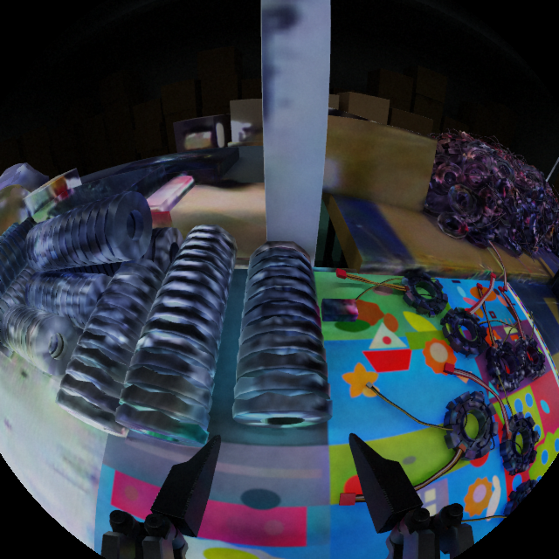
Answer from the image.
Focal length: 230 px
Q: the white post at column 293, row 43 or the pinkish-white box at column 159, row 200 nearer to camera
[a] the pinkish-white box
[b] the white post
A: b
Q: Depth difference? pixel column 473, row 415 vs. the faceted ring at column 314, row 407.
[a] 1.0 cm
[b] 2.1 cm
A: b
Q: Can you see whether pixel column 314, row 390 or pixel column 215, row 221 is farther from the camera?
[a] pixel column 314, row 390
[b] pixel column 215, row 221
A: b
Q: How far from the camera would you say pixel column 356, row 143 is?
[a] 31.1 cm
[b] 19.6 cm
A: a
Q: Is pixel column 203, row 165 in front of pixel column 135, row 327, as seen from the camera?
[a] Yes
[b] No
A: b
